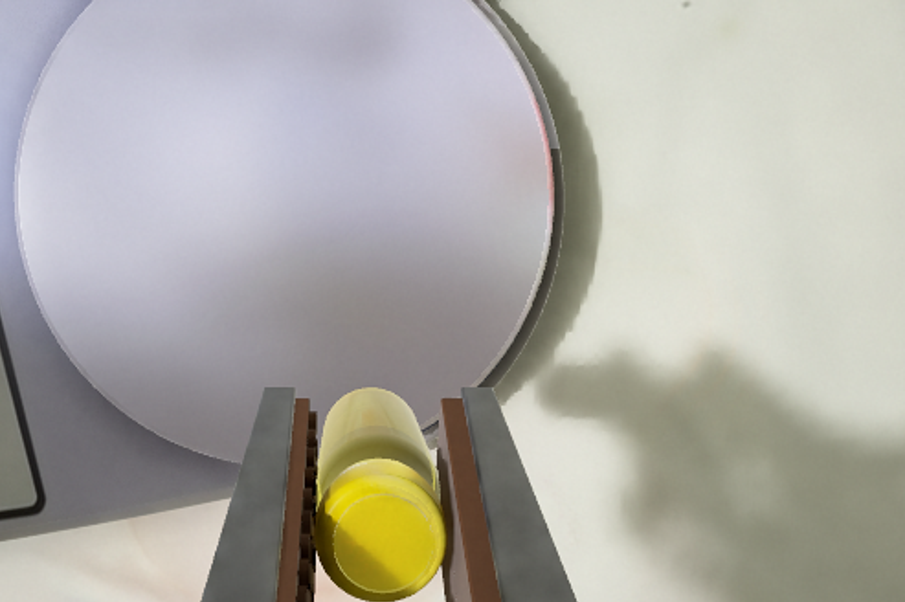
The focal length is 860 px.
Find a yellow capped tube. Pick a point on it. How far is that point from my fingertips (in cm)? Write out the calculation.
Where the fingertips would meet: at (378, 459), depth: about 12.5 cm
Yellow capped tube: at (397, 540), depth: about 10.3 cm
Forward = object depth - fingertip depth = 10.3 - 12.5 = -2.2 cm
Right of the fingertips: about 0.2 cm
Down from the fingertips: about 0.6 cm
Straight-line distance = sqrt(forward^2 + right^2 + down^2) = sqrt((-2.2)^2 + 0.2^2 + 0.6^2) = 2.3 cm
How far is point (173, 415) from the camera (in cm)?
23.3
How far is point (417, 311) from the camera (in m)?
0.23
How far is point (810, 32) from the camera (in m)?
0.26
